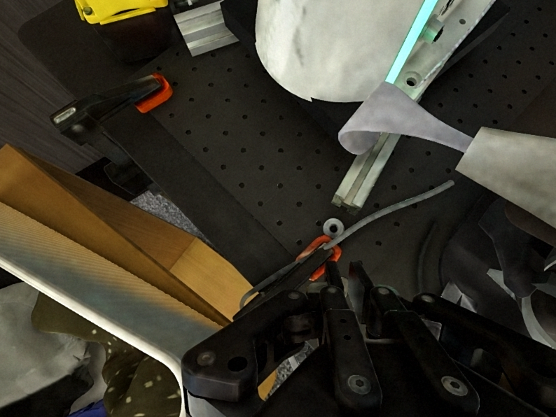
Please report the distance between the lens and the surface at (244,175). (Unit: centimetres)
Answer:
25.7 cm
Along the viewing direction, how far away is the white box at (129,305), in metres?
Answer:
0.199 m
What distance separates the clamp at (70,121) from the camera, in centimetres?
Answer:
24.5 cm
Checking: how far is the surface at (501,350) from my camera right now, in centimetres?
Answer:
8.3 cm
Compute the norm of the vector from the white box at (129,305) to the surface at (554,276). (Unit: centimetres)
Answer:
26.5 cm
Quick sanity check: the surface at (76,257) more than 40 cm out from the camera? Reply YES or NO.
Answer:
NO
